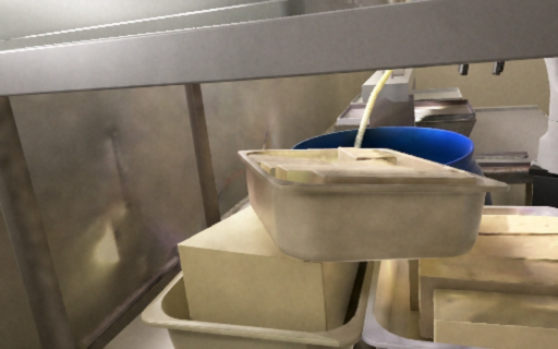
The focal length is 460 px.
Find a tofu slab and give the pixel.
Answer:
(519, 228)

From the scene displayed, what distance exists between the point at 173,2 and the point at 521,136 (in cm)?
173.9

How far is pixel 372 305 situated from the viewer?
59.5cm

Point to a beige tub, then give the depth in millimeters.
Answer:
(319, 229), 553 millimeters

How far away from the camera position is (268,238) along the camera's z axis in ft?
2.226

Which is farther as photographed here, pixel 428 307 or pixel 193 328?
pixel 428 307

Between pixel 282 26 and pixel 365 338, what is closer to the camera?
pixel 282 26

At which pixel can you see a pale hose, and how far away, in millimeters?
(387, 75), 1475 millimeters

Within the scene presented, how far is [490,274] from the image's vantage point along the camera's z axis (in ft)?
2.050

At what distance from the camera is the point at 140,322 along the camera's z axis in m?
0.791

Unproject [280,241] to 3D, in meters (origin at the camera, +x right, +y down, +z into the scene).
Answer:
(0.002, 0.085, 0.586)

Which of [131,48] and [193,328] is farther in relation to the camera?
[193,328]

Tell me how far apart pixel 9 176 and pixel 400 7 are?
46.3cm

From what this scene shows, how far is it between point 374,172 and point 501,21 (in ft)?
1.185

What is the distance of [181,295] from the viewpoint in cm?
70.6

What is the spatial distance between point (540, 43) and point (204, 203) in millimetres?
774

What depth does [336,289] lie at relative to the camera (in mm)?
666

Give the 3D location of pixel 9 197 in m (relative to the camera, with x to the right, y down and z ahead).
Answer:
(-0.308, 0.027, 0.527)

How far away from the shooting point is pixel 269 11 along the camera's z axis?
342 mm

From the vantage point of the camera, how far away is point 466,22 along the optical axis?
26.2 cm
